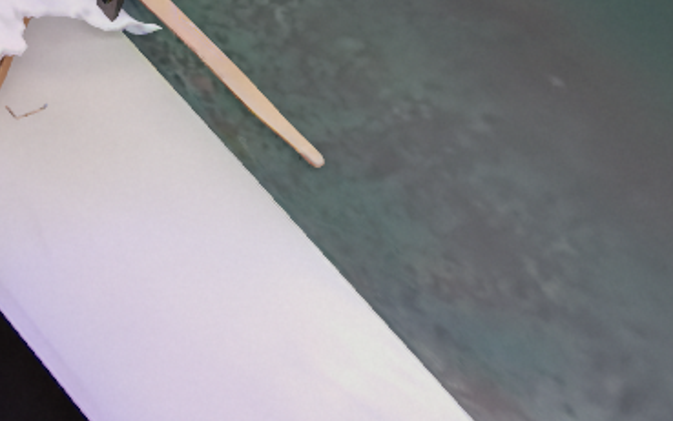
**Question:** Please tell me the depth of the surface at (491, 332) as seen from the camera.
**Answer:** 1133 mm

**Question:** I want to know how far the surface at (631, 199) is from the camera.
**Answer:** 1211 mm

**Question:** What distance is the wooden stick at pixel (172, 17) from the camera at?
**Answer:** 1222 mm

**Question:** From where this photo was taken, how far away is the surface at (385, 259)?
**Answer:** 1150 mm

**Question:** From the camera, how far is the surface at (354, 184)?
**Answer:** 1178 mm

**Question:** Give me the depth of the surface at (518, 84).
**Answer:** 1249 mm

